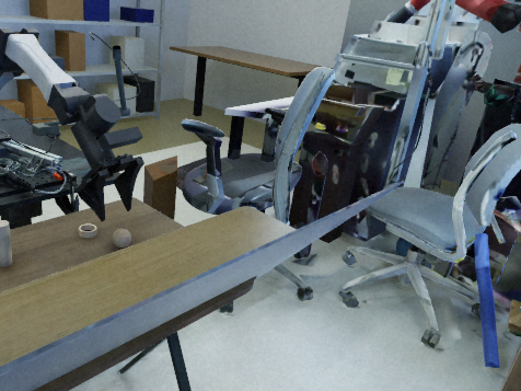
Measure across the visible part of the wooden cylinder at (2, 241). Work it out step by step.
Real span ≈ 9.4 cm
Edge pixels: (0, 220), (5, 265)
Span in pixels = √((5 - 0)² + (265 - 220)²) = 45 px
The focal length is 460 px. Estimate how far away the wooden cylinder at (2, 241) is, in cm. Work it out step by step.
Depth = focal length × real span / span in pixels = 460 × 9.4 / 45 = 96.1 cm
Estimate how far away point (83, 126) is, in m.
0.95
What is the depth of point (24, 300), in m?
0.61
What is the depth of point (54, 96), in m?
0.97
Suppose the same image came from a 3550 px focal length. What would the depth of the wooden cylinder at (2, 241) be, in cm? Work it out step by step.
Depth = focal length × real span / span in pixels = 3550 × 9.4 / 45 = 741.6 cm
